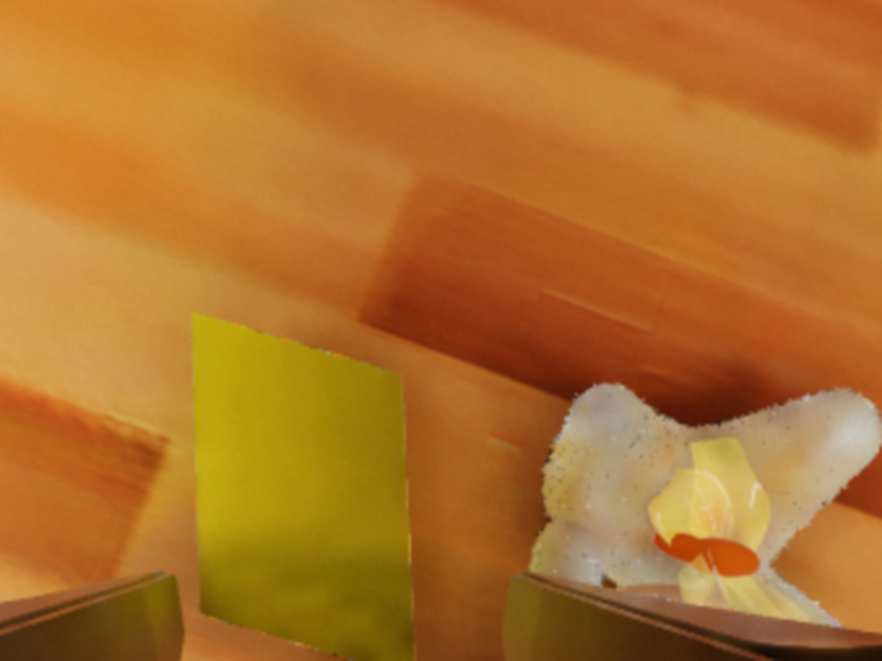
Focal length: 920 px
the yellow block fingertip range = 2.1cm.
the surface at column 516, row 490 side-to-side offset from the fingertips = 3.0cm to the right.
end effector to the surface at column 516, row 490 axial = 3.9cm.
